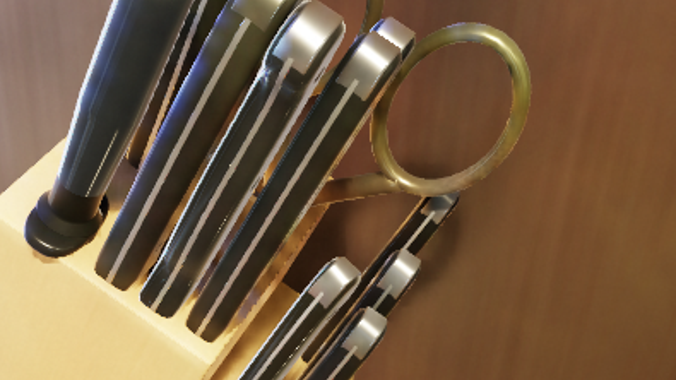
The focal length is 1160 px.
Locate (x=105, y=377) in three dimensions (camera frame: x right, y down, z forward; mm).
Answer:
(-79, 64, 387)

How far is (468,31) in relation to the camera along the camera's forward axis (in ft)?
1.137

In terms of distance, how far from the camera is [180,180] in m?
0.327

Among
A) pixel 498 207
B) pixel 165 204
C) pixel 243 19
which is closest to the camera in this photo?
pixel 243 19

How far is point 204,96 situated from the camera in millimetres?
306

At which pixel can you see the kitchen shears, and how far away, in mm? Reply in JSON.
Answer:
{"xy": [384, 182], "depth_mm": 388}

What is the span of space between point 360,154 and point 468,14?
0.079m

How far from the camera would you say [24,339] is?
394mm

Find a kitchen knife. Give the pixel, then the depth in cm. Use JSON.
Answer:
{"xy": [271, 219], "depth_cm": 32.6}

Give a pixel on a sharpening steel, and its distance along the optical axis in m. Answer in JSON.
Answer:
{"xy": [137, 11], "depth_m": 0.306}

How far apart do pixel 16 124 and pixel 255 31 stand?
269mm

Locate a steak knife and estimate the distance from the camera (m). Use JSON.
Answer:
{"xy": [286, 344], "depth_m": 0.349}

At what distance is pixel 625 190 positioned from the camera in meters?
0.426

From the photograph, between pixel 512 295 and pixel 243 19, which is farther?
pixel 512 295

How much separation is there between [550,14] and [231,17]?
147 mm

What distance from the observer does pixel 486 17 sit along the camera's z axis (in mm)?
410

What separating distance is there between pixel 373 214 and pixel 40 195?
0.151 meters

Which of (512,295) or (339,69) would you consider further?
(512,295)

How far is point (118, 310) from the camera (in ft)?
1.199

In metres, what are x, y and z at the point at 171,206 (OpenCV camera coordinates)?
(-0.049, 0.005, 0.336)

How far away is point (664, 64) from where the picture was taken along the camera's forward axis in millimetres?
394
